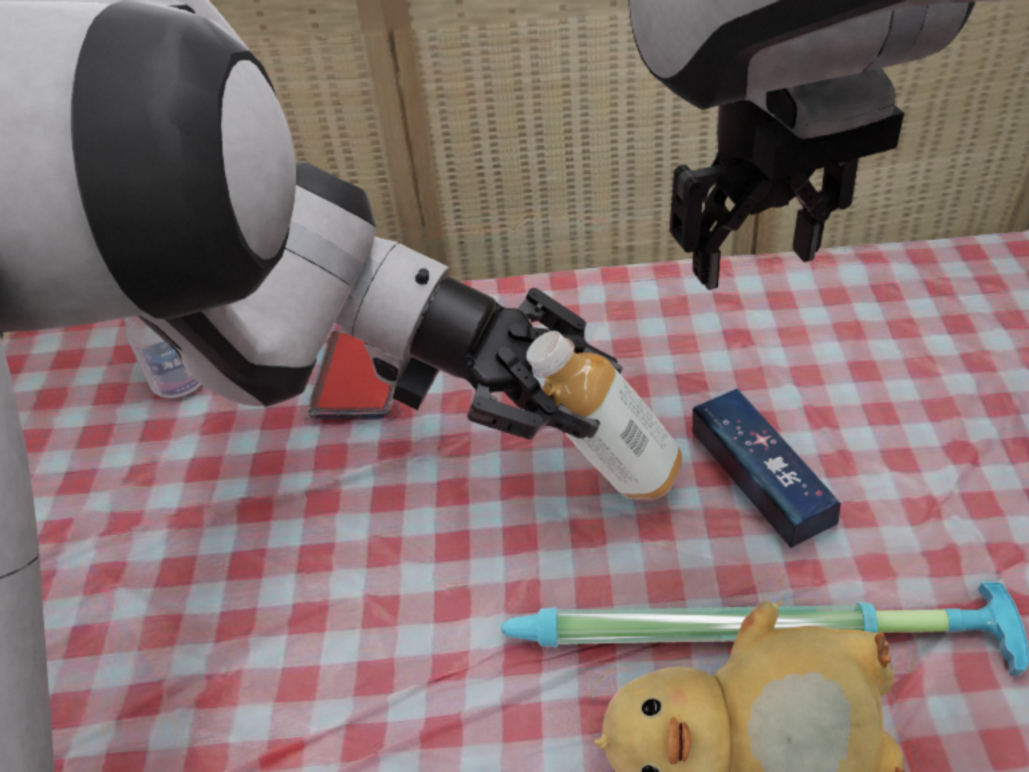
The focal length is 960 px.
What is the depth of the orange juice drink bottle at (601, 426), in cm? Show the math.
Real size ~ 7.0 cm
Opposite edges: (577, 448), (638, 396)
Size in the image = sqrt((638 - 577)**2 + (448 - 396)**2) = 80 px
Depth = focal length * real size / size in the image = 960 * 7.0 / 80 = 84.0 cm
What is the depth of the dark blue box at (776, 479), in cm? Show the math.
Real size ~ 16.4 cm
Opposite edges: (709, 400), (821, 532)
Size in the image = sqrt((821 - 709)**2 + (532 - 400)**2) = 173 px
Depth = focal length * real size / size in the image = 960 * 16.4 / 173 = 91.0 cm
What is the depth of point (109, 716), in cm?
75.7
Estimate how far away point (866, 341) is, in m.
1.04
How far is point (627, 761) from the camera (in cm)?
64.9
